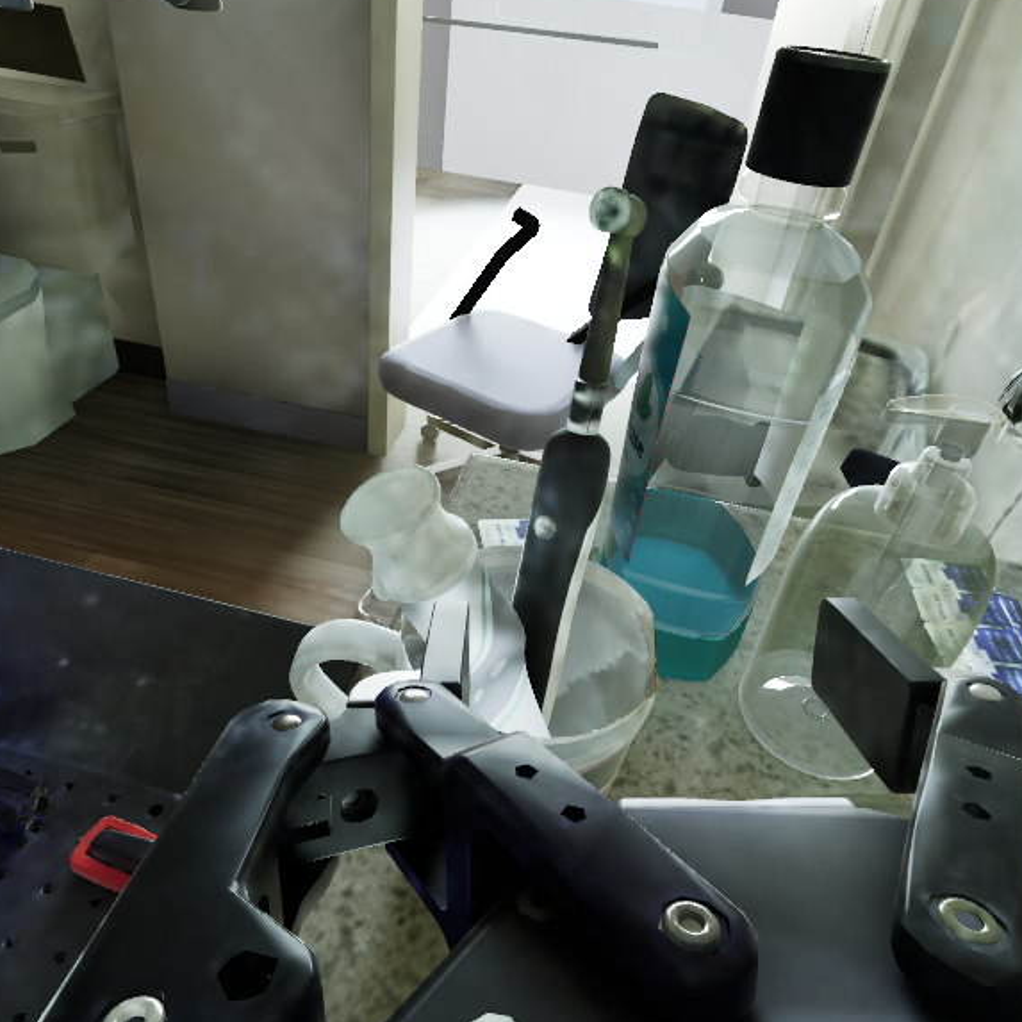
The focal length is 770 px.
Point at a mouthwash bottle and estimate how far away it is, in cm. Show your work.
Pixel: (703, 500)
Opposite edges: (678, 679), (790, 183)
Apparent span = √((790 - 678)² + (679 - 183)²) = 508 px
Physical span ≈ 22.6 cm
Depth = focal length × physical span / apparent span = 770 × 22.6 / 508 = 34.3 cm
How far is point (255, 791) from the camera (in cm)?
9.6
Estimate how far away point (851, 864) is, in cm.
8.7
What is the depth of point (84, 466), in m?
1.860
